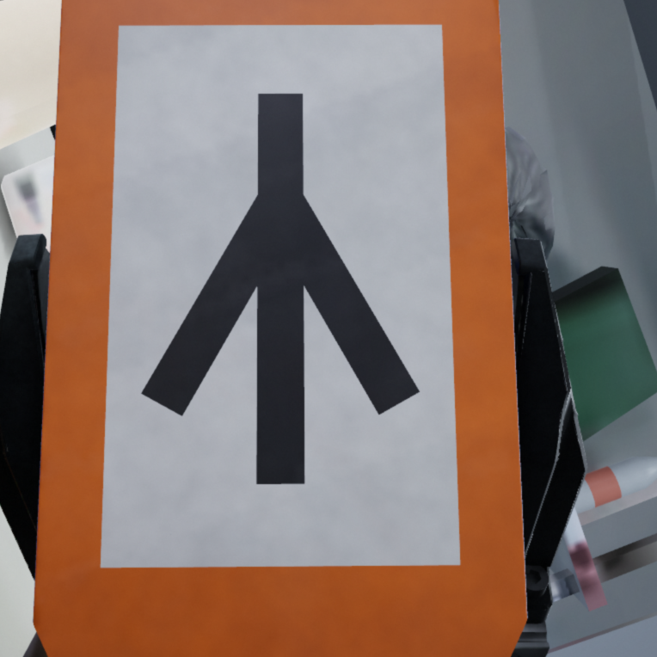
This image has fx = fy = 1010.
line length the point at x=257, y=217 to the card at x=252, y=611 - 2.0 in
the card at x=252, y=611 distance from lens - 4.8 in
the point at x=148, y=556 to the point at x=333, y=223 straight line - 1.9 in
